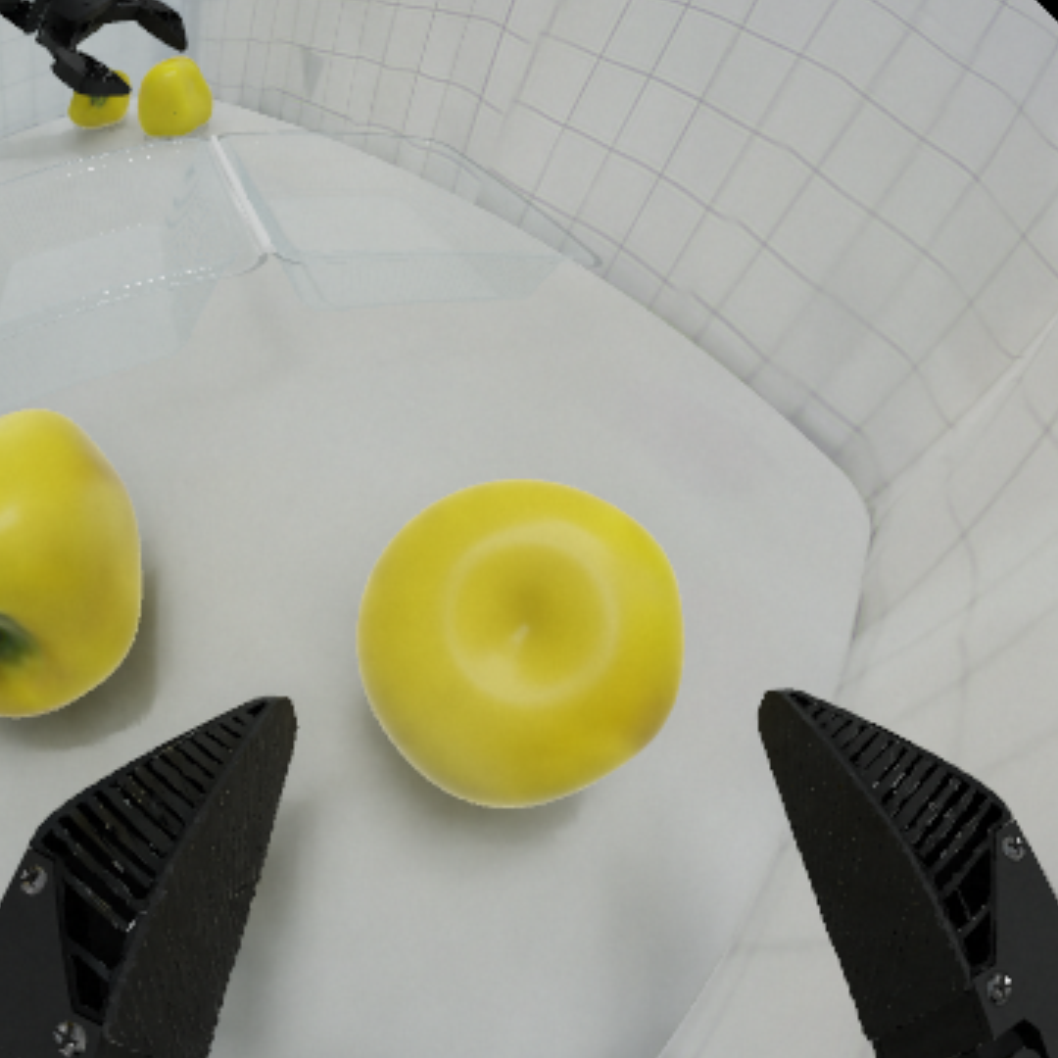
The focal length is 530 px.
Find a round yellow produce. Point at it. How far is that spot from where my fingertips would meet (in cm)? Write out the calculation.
Where the fingertips would meet: at (530, 652), depth ≈ 11.2 cm
Round yellow produce: at (504, 677), depth ≈ 9.4 cm
Ahead = object depth - fingertip depth = 9.4 - 11.2 = -1.8 cm
Right of the fingertips ≈ -0.6 cm
Down from the fingertips ≈ 0.1 cm
Distance = √(ahead² + right² + down²) = √((-1.8)² + (-0.6)² + 0.1²) = 1.9 cm
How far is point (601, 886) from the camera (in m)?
0.14
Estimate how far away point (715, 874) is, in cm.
14.9
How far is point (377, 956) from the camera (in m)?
0.11
